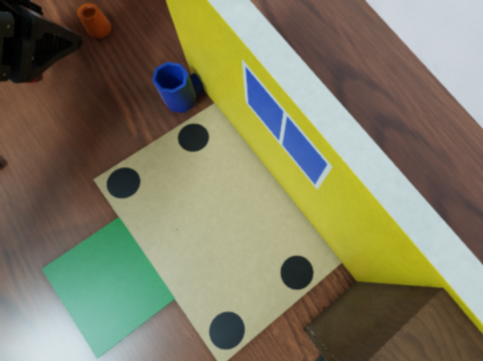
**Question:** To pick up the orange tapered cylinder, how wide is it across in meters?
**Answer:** approx. 0.027 m

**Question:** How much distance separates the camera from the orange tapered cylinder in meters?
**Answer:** approx. 0.409 m

